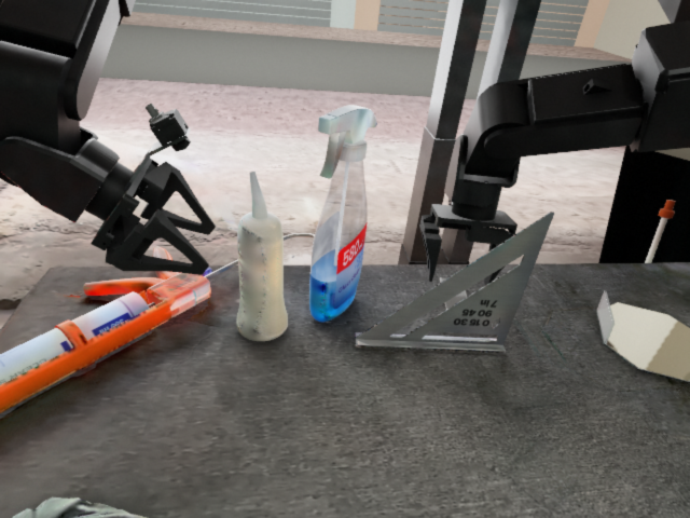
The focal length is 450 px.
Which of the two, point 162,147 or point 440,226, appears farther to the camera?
point 440,226

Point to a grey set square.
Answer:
[495, 303]

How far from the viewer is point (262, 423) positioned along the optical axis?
446mm

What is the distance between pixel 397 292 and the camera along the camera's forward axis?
642 millimetres

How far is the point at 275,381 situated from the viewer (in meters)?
0.491

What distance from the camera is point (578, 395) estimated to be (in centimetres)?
51.1

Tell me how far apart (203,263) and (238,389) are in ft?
0.460

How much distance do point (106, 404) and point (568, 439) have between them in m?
0.473

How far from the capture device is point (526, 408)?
0.489 meters

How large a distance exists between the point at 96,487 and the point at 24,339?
22.7cm

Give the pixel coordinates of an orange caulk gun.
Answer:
(112, 330)

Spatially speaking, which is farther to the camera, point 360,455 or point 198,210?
point 198,210

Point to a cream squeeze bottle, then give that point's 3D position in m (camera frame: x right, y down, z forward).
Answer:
(264, 248), at (-0.085, -0.011, 0.470)

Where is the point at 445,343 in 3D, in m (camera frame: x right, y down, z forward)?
(0.126, 0.106, 0.556)

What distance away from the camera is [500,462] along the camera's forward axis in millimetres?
432

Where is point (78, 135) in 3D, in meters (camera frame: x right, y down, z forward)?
(-0.256, -0.118, 0.428)

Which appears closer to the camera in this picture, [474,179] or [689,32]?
[689,32]

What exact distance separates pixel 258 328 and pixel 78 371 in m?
0.194

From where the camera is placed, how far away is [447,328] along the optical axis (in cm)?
54.4

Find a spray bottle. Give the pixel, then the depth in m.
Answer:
(349,205), 0.501 m

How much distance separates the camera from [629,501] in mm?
410
